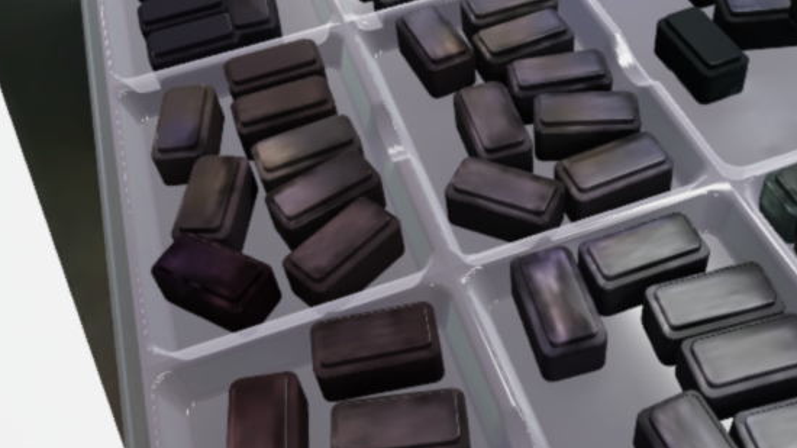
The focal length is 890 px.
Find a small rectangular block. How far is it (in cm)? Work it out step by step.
Location: (710, 70)
Opposite edges: (662, 18), (737, 93)
Span in the image = sqrt((737 - 662)^2 + (93 - 18)^2) = 106 px
Physical span: about 3.0 cm
Depth = focal length * physical span / span in the image = 890 * 3.0 / 106 = 25.2 cm
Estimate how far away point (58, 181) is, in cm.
24.9
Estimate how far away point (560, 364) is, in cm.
18.7
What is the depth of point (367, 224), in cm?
20.9
